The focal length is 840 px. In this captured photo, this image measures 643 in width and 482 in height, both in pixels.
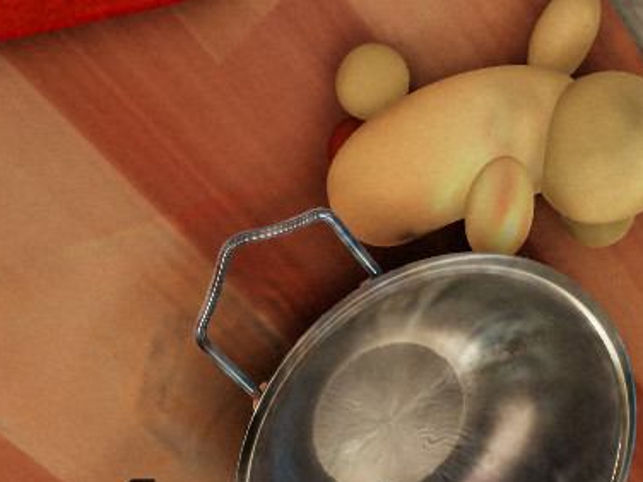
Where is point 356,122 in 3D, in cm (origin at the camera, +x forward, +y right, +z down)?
(18.4, 0.7, -2.5)

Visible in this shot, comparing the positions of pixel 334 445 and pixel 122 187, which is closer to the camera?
pixel 122 187

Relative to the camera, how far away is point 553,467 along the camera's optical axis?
21.0 cm

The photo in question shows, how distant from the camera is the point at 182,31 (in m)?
0.17

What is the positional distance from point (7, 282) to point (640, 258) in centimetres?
15.7

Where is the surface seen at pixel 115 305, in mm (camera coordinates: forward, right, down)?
(177, -44, 14)

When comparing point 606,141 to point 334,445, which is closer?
point 606,141

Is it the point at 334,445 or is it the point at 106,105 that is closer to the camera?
the point at 106,105

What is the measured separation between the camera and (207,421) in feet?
0.62

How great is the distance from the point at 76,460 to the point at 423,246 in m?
0.09

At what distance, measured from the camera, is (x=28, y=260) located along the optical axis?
0.17 meters

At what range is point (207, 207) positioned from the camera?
0.18 m

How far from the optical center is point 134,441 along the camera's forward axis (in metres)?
0.18

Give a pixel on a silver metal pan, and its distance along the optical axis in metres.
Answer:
(507,393), 0.213 metres

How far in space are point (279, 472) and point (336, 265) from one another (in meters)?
0.05

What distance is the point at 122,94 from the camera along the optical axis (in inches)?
6.68

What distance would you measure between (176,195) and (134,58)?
0.03 m

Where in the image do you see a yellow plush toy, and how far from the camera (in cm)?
(462, 156), 17.8 cm

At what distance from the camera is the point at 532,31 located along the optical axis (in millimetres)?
201
